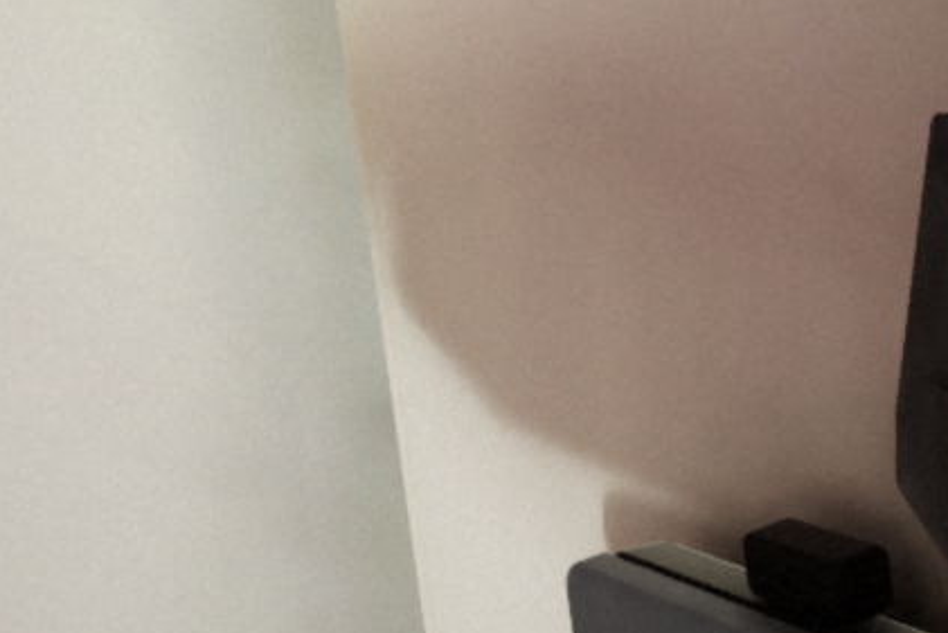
Input: The small black block — how much sideways and how much up or down to line up? (in centimeters) No need to be exact.
Output: right by 5 / down by 5
Input: Looking through the gripper camera, what's the vertical distance between the gripper's aim line and the spot at pixel x=647, y=622? (in centimeters) No need to be exact.
Output: down by 7
Input: Compute the up-down displacement of the spot at pixel x=615, y=557 from the gripper's pointing axis in the tool frame. (in centimeters) No need to be exact.
Output: down by 7
Input: Give the up/down error between the gripper's forward axis and the spot at pixel x=615, y=566, measured in the wrist camera view. (in centimeters) No need to be exact.
Output: down by 7
Input: For the next grasp on the spot at pixel x=615, y=557, shift left or shift right?
Output: right
Input: what's the forward distance to the spot at pixel x=647, y=622 from the fingertips along the tool axis
(in centimeters) No need to be exact. Number only.
Output: 6
Input: Say whether the arm needs to shift left or right to align with the spot at pixel x=647, y=622.
Output: right
Input: Along the approach axis only, how far from the fingertips to the small black block? (in centimeters) No need to be exact. Number only.
Output: 5
